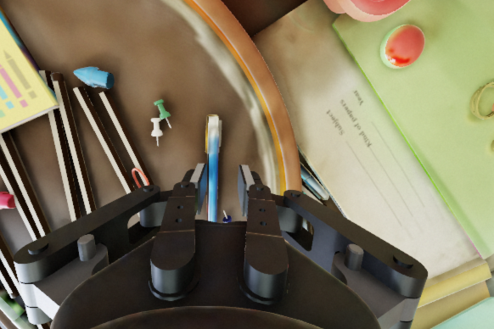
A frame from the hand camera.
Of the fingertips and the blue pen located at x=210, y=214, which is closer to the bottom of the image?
The blue pen located at x=210, y=214 is closer to the bottom edge than the fingertips.

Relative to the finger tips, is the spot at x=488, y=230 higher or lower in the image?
In the image, the spot at x=488, y=230 appears lower than the finger tips.

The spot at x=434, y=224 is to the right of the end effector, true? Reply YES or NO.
YES

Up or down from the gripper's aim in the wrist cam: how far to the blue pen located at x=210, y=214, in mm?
Go 36 mm down.

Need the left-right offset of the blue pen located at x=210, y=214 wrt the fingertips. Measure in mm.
For the blue pen located at x=210, y=214: 10 mm to the left.

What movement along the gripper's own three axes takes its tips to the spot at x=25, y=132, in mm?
Roughly 160 mm to the left, 33 mm up and 15 mm forward.

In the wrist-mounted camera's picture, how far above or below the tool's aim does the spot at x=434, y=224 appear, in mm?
61 mm down in the tool frame.

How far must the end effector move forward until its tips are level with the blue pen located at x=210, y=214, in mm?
The blue pen located at x=210, y=214: 8 mm.

